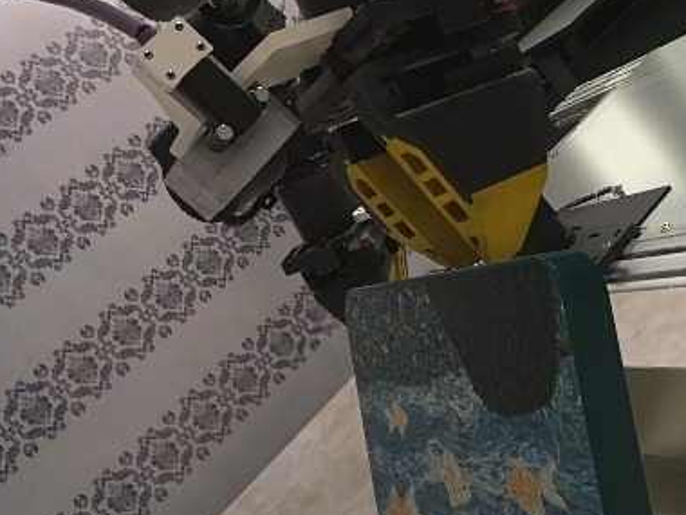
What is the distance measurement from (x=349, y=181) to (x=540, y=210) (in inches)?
16.71

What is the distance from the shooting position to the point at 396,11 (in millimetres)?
247

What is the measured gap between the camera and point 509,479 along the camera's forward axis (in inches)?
10.03

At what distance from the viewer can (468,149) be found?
26.4cm

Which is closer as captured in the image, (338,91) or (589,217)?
(338,91)

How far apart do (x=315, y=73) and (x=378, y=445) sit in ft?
0.545

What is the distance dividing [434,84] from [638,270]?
398mm

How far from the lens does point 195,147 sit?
261 millimetres

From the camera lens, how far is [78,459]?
2.909 ft

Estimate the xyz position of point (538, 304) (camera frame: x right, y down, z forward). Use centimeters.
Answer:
(5.7, 1.4, 22.5)

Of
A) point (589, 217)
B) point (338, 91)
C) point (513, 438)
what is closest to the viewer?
point (513, 438)

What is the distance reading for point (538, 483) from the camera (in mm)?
239

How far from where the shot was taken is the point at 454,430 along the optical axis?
0.287 m

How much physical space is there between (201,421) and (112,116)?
36.6cm

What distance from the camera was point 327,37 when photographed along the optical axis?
0.273 meters

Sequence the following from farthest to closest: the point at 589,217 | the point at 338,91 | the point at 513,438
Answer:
the point at 589,217, the point at 338,91, the point at 513,438

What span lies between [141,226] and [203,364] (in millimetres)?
174

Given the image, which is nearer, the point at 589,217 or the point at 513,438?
the point at 513,438

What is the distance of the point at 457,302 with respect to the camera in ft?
0.886

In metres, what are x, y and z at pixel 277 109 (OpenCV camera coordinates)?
(-0.022, -0.051, 0.272)

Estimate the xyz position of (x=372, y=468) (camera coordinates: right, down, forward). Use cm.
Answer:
(1.5, 9.7, 36.8)

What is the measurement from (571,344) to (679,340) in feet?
1.036
